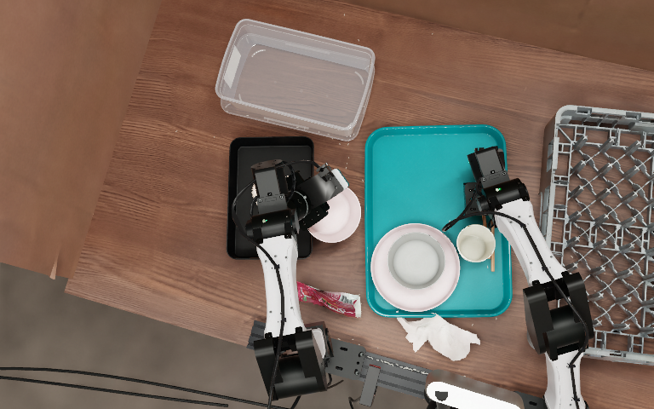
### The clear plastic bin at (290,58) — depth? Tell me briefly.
It's 173 centimetres away.

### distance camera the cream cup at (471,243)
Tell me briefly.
About 161 centimetres.

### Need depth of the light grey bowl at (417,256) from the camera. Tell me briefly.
It's 162 centimetres away.

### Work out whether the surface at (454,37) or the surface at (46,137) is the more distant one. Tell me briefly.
The surface at (454,37), I'd say.

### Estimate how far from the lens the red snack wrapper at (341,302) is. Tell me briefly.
About 161 centimetres.

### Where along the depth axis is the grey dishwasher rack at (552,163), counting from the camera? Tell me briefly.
It's 154 centimetres away.

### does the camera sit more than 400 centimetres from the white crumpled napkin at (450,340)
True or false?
False

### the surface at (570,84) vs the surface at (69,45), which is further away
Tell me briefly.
The surface at (570,84), I'd say.

